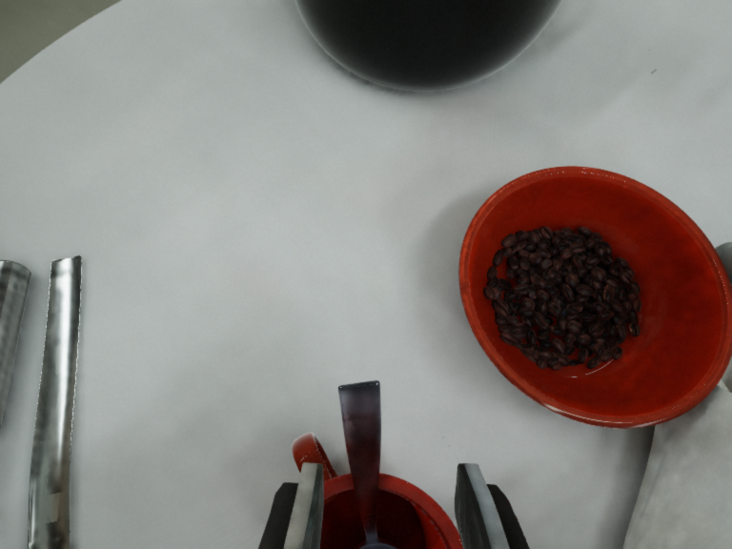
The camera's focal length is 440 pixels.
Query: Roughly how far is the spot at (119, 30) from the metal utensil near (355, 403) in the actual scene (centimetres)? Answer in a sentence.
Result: The actual distance between the spot at (119, 30) and the metal utensil near (355, 403) is close to 41.5 centimetres.
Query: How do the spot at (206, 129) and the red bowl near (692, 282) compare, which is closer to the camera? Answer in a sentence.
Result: Out of the spot at (206, 129) and the red bowl near (692, 282), closest to the camera is the red bowl near (692, 282).
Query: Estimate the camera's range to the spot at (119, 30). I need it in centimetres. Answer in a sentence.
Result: In camera coordinates, the spot at (119, 30) has a depth of 39.7 centimetres.
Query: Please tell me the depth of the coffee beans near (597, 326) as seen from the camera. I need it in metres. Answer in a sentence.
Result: Measured from the camera, the coffee beans near (597, 326) is 0.298 metres away.
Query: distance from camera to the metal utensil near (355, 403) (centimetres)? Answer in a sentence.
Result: The distance from the camera to the metal utensil near (355, 403) is 16.5 centimetres.
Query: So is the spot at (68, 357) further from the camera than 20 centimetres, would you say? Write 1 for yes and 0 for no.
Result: 1
